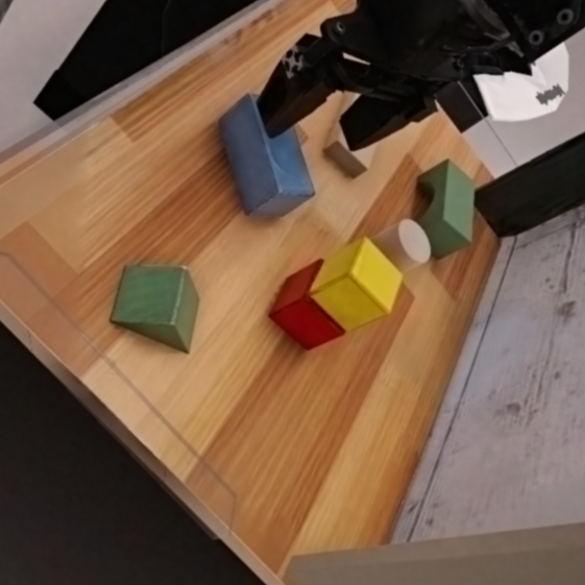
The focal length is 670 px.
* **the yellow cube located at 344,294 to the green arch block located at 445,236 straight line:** 156 mm
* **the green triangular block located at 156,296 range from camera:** 283 mm
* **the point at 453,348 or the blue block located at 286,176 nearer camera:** the blue block located at 286,176
